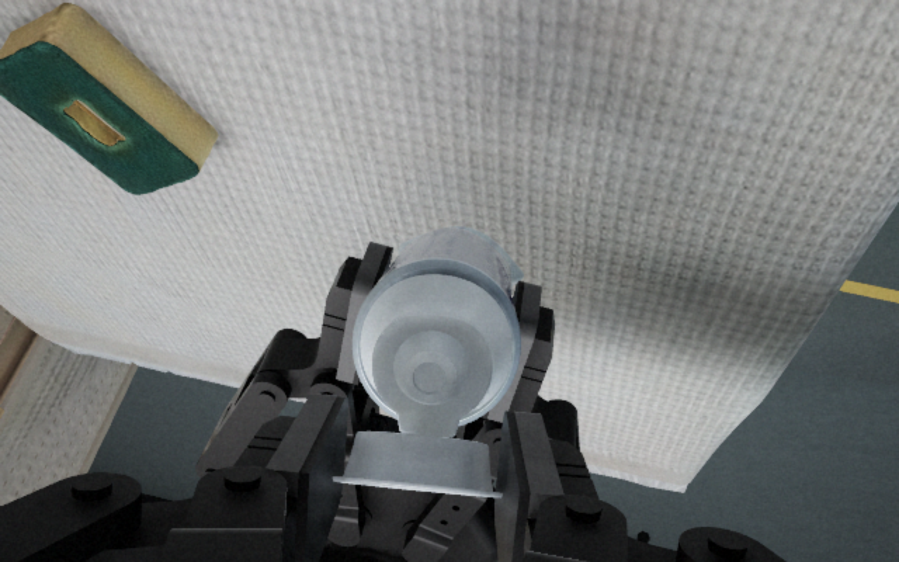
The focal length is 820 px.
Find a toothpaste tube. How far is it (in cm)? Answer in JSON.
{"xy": [465, 354], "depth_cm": 16.0}
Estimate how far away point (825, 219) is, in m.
0.39
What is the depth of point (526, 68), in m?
0.36
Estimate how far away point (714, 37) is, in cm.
31.9
